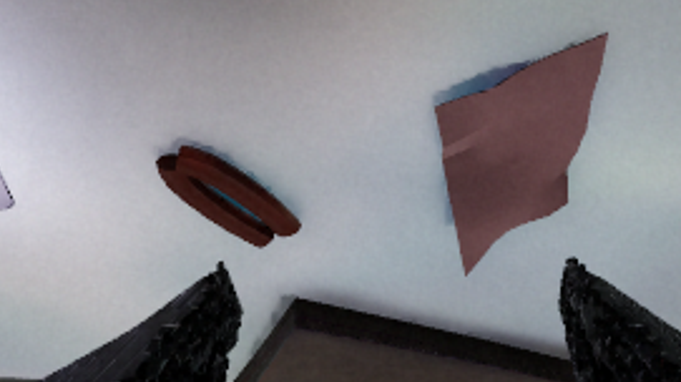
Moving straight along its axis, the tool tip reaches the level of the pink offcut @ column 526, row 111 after twelve centimetres.
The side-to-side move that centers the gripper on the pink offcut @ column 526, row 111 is six centimetres right.
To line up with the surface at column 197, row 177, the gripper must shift left.
